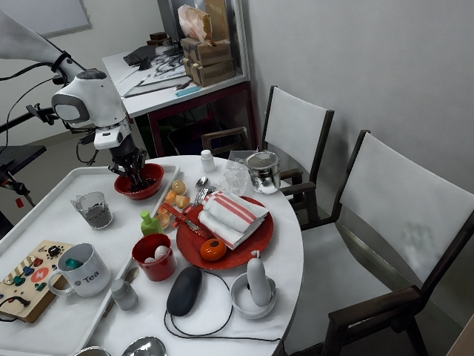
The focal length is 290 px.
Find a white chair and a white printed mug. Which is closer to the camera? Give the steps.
White chair: pixel (401, 211), depth ≈ 90.4 cm
White printed mug: pixel (92, 280), depth ≈ 65.3 cm
Depths: 65.3 < 90.4
Closer: white printed mug
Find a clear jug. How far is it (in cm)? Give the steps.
Position in the image: (82, 207)
Endpoints: (85, 194), (99, 229)
Span in the image = √((99 − 85)² + (229 − 194)²) = 38 px
Physical span ≈ 11.2 cm
Distance = focal length × physical span ÷ span in the image = 290 × 11.2 ÷ 38 = 85.5 cm
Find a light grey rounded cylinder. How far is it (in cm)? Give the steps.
Position in the image: (262, 289)
Endpoints: (229, 298), (269, 278)
Span in the image = √((269 − 229)² + (298 − 278)²) = 45 px
Physical span ≈ 9.2 cm
Distance = focal length × physical span ÷ span in the image = 290 × 9.2 ÷ 45 = 59.3 cm
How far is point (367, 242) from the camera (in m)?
1.434
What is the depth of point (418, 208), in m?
0.841
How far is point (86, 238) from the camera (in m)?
0.833
